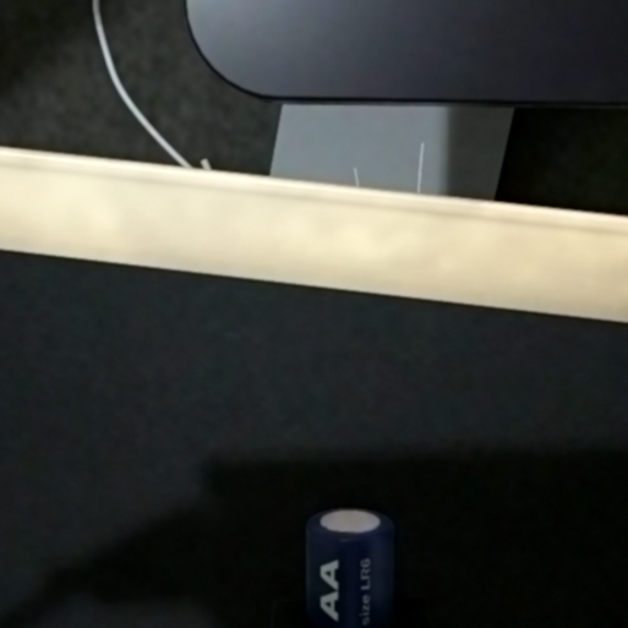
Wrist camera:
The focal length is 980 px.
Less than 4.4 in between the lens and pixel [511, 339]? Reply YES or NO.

NO

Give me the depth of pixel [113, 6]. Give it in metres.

I'd estimate 0.922 m.

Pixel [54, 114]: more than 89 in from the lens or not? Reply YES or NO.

NO

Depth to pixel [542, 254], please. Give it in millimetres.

Looks like 198 mm.

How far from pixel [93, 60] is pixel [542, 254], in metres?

Around 0.807 m, point to point.

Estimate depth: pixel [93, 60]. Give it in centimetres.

Depth: 93.0 cm.

